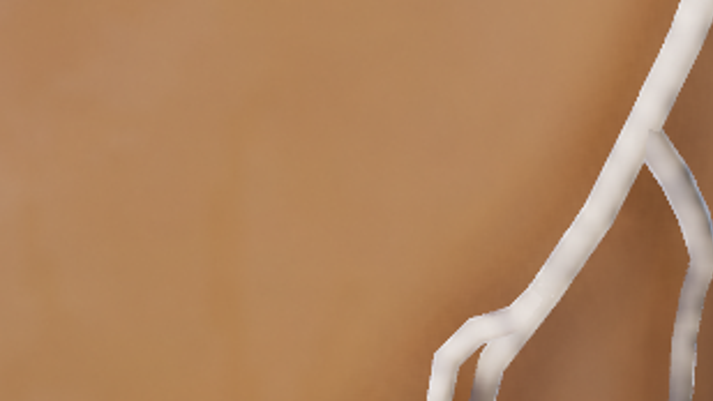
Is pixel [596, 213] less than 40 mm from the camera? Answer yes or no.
no

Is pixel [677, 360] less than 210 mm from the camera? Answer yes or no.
yes

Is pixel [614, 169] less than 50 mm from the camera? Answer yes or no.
no

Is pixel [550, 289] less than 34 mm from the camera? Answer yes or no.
no

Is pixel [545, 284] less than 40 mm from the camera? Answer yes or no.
no

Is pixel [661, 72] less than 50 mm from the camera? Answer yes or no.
no

